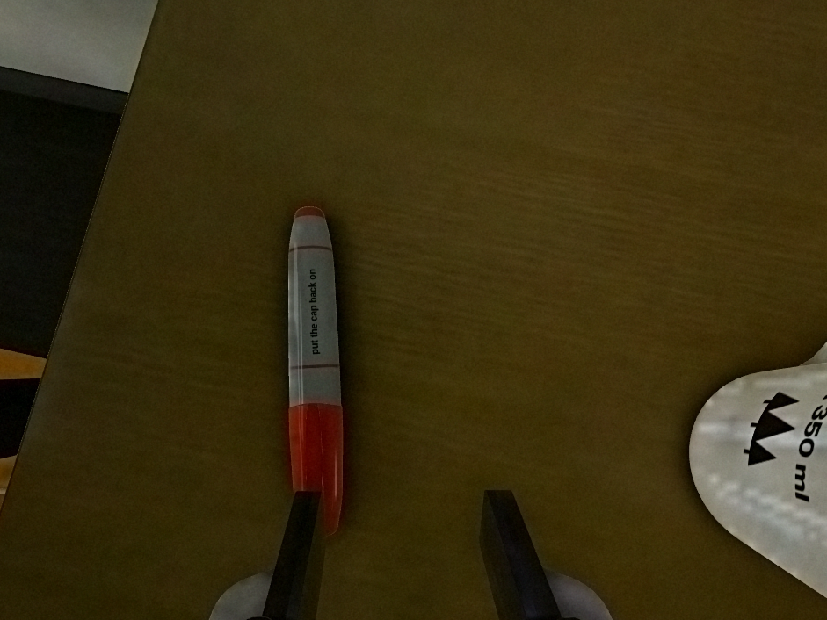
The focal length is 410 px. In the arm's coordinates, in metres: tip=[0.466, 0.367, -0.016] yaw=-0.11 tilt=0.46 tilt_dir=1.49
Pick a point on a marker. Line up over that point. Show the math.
Marker: at (307, 293)
Going straight down, the gripper lands at: (398, 467)
Error right in the image ≈ -0.038 m
Error up in the image ≈ 0.074 m
Image right, in the arm's axes = (cos(yaw), sin(yaw)) = (cos(-0.11), sin(-0.11)) = (0.994, -0.110)
Image up, in the arm's axes = (-sin(yaw), cos(yaw)) = (0.110, 0.994)
Move = error right × image right + error up × image up = -0.038 × (0.994, -0.110) + 0.074 × (0.110, 0.994) = (-0.030, 0.078) m
Target = tip + move = (0.466, 0.367) + (-0.030, 0.078) = (0.436, 0.445) m
Distance to move = √((-0.030)² + 0.078²) = 0.084 m
Lined up before the move (within 0.02 m)? 0.084 ≥ 0.02, so no
